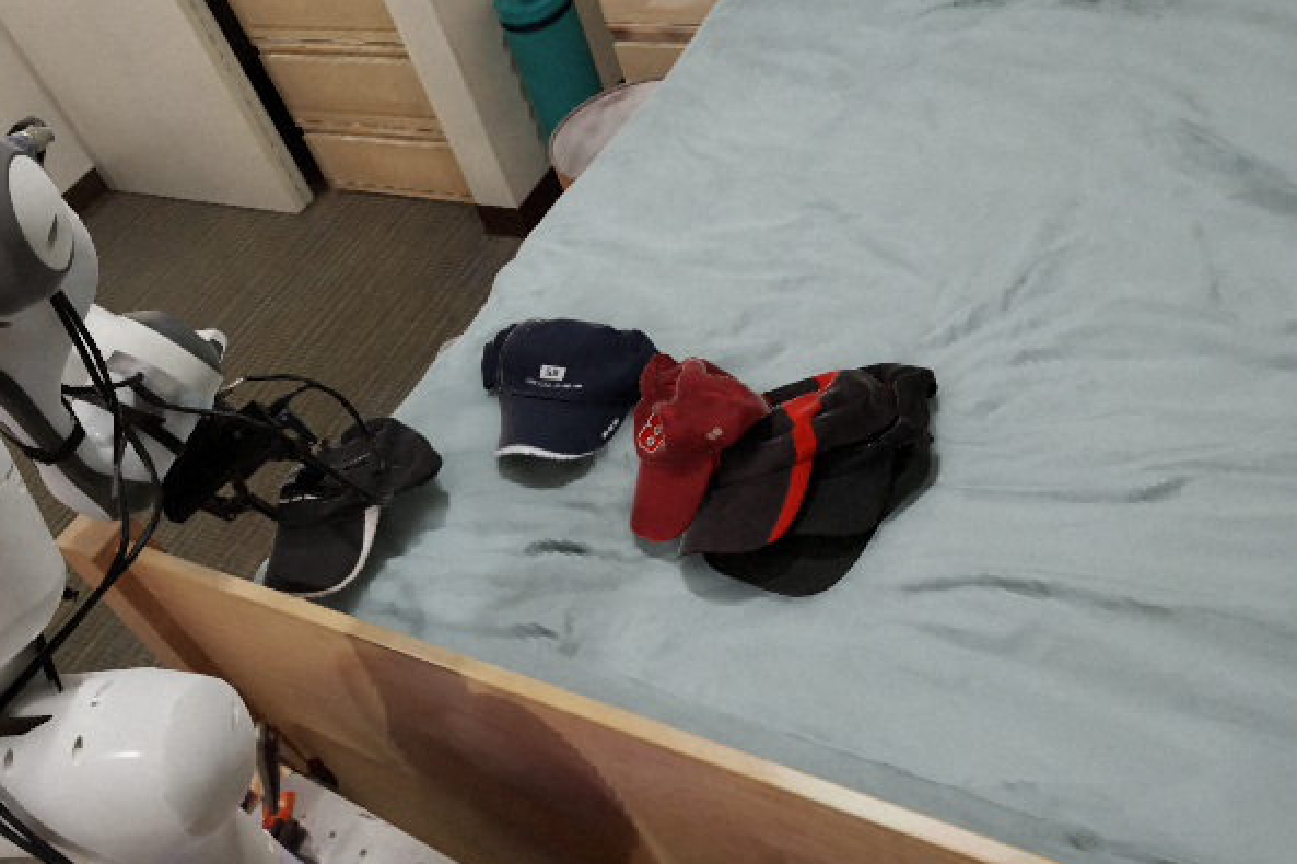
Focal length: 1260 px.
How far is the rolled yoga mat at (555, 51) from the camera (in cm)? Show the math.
Actual size ~ 17.0 cm
Edge pixels: (518, 66), (588, 39)
Size in pixels = sqrt((588 - 518)**2 + (66 - 39)**2) = 75 px
Distance = focal length * actual size / size in pixels = 1260 * 17.0 / 75 = 285.6 cm
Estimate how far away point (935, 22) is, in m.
1.84
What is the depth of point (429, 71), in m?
2.88
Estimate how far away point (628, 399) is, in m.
1.44
